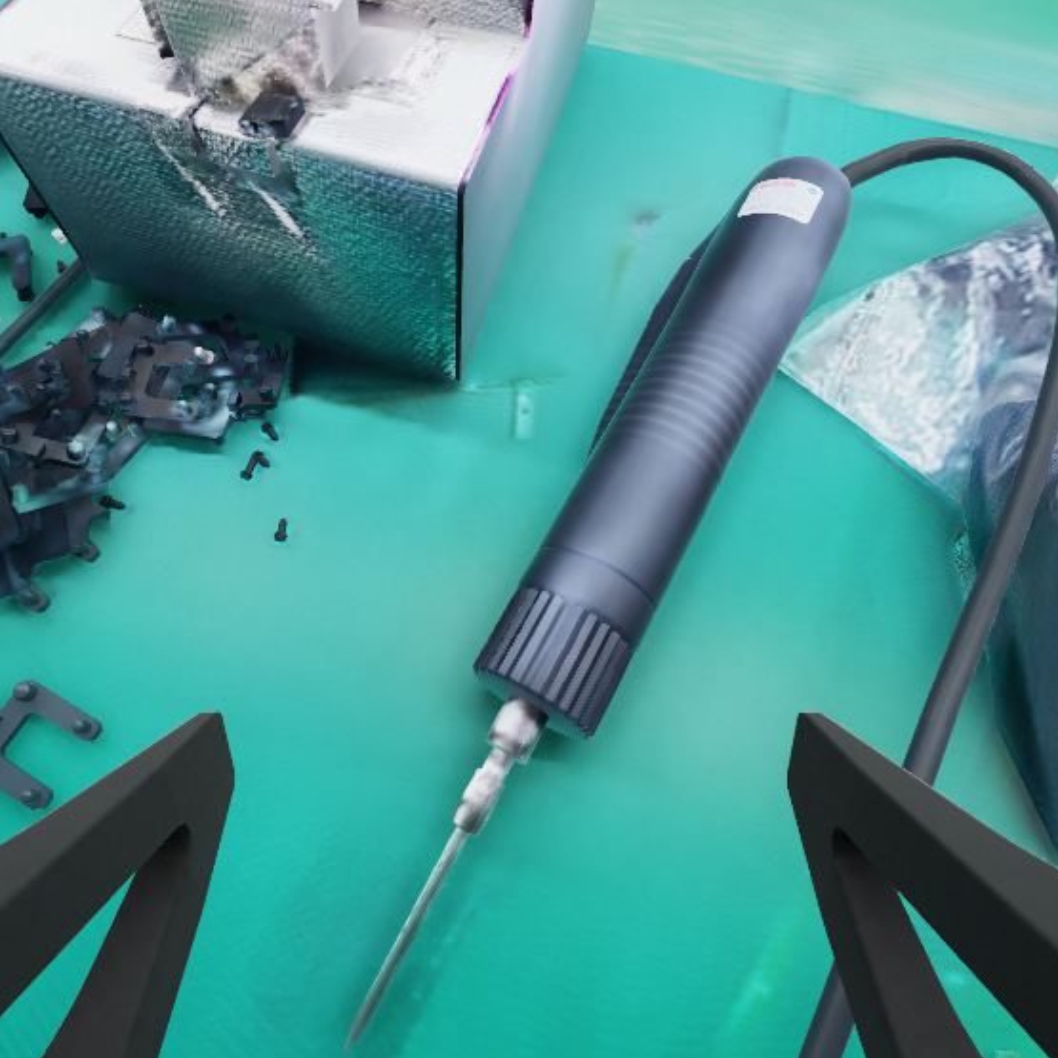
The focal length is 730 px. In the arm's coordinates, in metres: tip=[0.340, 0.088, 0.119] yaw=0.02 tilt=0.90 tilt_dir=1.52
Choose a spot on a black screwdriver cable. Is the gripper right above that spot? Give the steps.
Black screwdriver cable: at (971, 624)
Spot straight below the gripper: (487, 774)
Error right in the image ≈ 0.101 m
Error up in the image ≈ 0.027 m
Image right, in the arm's axes = (cos(yaw), sin(yaw)) = (cos(0.02), sin(0.02)) = (1.000, 0.020)
Image up, in the arm's axes = (-sin(yaw), cos(yaw)) = (-0.020, 1.000)
Move = error right × image right + error up × image up = 0.101 × (1.000, 0.020) + 0.027 × (-0.020, 1.000) = (0.100, 0.029) m
New position = tip + move = (0.340, 0.088) + (0.100, 0.029) = (0.440, 0.117) m
Length of the move = √(0.100² + 0.029²) = 0.104 m
Lined up (within 0.02 m)? 0.104 ≥ 0.02, so no
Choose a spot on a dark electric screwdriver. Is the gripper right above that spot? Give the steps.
Dark electric screwdriver: at (744, 319)
Spot straight below the gripper: (487, 774)
Error right in the image ≈ 0.070 m
Error up in the image ≈ 0.114 m
Image right, in the arm's axes = (cos(yaw), sin(yaw)) = (cos(0.02), sin(0.02)) = (1.000, 0.020)
Image up, in the arm's axes = (-sin(yaw), cos(yaw)) = (-0.020, 1.000)
Move = error right × image right + error up × image up = 0.070 × (1.000, 0.020) + 0.114 × (-0.020, 1.000) = (0.068, 0.115) m
New position = tip + move = (0.340, 0.088) + (0.068, 0.115) = (0.408, 0.203) m
Length of the move = √(0.068² + 0.115²) = 0.134 m
Lined up (within 0.02 m)? 0.134 ≥ 0.02, so no
